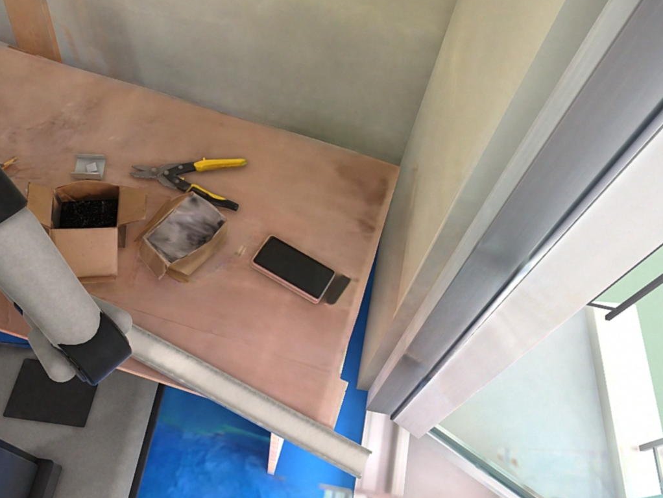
Q1. Work out how much farther the open cardboard box @ (x=99, y=249) lies from the camera than the spot at pixel (x=494, y=237) does.
A) 11.5 inches
B) 16.7 inches
A1. A) 11.5 inches

Q2. What depth would a depth sensor at the camera report for the short silver channel @ (x=82, y=166)?
A) 14.9 inches
B) 22.5 inches
C) 51.2 inches
D) 33.9 inches
A2. C) 51.2 inches

Q3. How far from the black topped slab @ (x=308, y=275) is the open cardboard box @ (x=99, y=249)?
A) 15.6 inches
B) 9.5 inches
A3. A) 15.6 inches

Q4. So how far is the short silver channel @ (x=82, y=166) from the long silver metal channel @ (x=187, y=365)?
A) 19.5 inches
B) 7.3 inches
C) 31.9 inches
D) 12.0 inches
A4. A) 19.5 inches

Q5. Depth estimate for the spot at pixel (x=47, y=487), please.
A) 56.3 inches
B) 108.0 inches
A5. A) 56.3 inches

Q6. Estimate the distance that separates the spot at pixel (x=486, y=360) and the spot at pixel (x=213, y=151).
A) 41.4 inches
B) 86.2 inches
C) 28.7 inches
D) 59.7 inches
A6. C) 28.7 inches

Q7. Depth of the long silver metal channel @ (x=187, y=365) from the viewer?
A) 44.5 inches
B) 26.8 inches
A7. A) 44.5 inches

Q8. Report the point-to-point distance between the spot at pixel (x=496, y=325) and the spot at pixel (x=47, y=487).
A) 4.9 inches
B) 42.7 inches
C) 10.1 inches
D) 20.8 inches
A8. B) 42.7 inches

